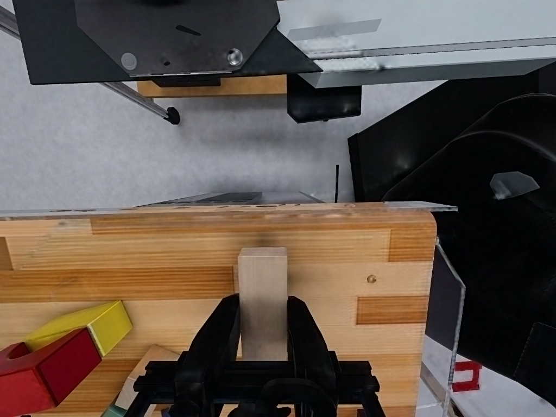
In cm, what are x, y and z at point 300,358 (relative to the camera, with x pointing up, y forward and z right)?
(-6.3, 7.6, 0.9)

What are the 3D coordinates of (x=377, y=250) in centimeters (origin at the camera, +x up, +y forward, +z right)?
(-3.6, 15.6, 8.5)

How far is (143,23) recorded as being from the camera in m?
0.108

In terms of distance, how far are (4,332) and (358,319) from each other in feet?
1.065

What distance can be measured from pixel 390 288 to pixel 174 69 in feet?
0.756

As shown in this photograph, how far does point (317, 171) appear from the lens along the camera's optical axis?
0.674 meters

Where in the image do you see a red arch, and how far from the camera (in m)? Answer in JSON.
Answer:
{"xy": [22, 380], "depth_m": 0.104}

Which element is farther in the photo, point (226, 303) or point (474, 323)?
point (474, 323)

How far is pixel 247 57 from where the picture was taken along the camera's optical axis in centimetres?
11.0

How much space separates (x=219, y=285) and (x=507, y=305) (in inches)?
12.81

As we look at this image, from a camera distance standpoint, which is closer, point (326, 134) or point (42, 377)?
point (42, 377)

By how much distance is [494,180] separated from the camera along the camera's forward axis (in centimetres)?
20.0

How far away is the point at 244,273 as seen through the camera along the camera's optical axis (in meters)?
0.107

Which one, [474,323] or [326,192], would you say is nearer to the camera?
[474,323]

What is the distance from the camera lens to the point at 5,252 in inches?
6.12

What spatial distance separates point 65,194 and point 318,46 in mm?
1005

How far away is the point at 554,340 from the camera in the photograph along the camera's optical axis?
15.8cm

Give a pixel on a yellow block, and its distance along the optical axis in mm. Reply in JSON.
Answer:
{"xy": [111, 318], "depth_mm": 149}

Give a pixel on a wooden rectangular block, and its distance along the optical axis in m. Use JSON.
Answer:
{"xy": [265, 329], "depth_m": 0.113}

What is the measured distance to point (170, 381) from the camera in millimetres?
74
